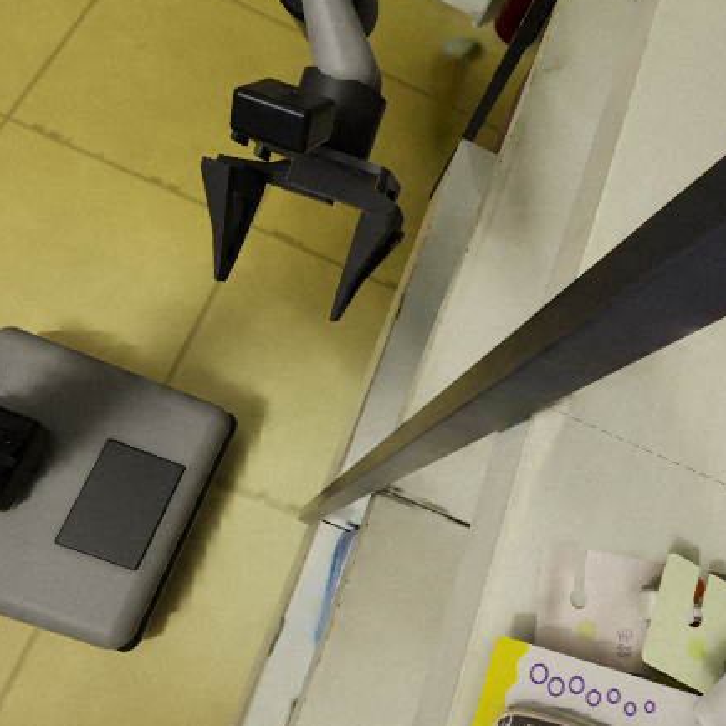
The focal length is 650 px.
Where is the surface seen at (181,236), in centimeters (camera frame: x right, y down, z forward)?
(-42.7, -30.2, 160.6)

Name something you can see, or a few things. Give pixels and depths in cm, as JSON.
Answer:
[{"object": "toothbrush packet", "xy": [544, 708], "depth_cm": 26.7}]

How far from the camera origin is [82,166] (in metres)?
1.614

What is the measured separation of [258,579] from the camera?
4.648ft

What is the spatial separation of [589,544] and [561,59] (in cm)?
87.2

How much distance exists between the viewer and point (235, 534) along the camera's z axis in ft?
4.708

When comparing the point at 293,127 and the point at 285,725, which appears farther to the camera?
the point at 285,725

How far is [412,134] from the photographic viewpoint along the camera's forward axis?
1801 millimetres

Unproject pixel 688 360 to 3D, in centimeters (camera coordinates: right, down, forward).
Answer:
(18.3, -0.1, 35.0)

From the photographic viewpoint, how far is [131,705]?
1317 millimetres

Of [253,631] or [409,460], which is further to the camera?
[253,631]

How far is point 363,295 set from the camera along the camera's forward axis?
1.641 m

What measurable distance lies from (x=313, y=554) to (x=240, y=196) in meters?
0.850

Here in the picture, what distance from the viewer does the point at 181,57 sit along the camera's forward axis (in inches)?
68.65

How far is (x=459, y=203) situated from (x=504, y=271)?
64.3 centimetres

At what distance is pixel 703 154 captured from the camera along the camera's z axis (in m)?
0.394

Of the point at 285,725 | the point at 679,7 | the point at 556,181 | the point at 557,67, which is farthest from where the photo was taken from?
the point at 285,725

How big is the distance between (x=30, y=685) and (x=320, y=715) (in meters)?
0.903
